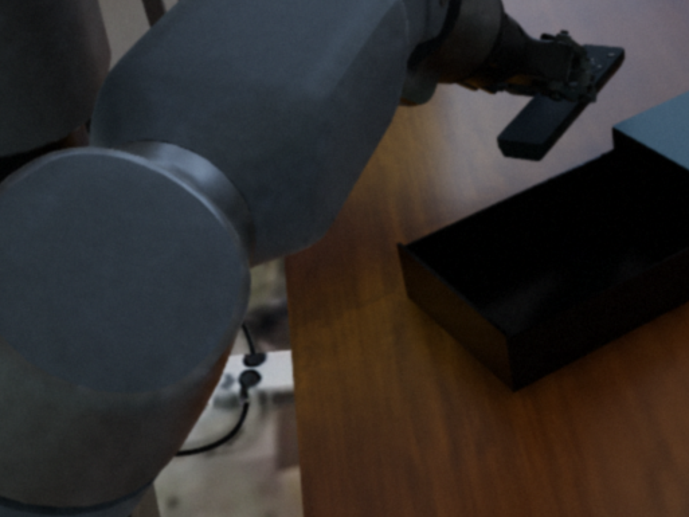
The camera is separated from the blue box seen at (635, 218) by ninety-three centimetres.
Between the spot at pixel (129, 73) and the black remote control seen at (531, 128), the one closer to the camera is the spot at pixel (129, 73).
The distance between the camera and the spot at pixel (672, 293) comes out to eighty-three centimetres.
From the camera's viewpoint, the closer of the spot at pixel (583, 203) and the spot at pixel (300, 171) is the spot at pixel (300, 171).
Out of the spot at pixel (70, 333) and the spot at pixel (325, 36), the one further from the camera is the spot at pixel (325, 36).
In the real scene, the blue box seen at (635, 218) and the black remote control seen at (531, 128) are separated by eleven centimetres, point to point.
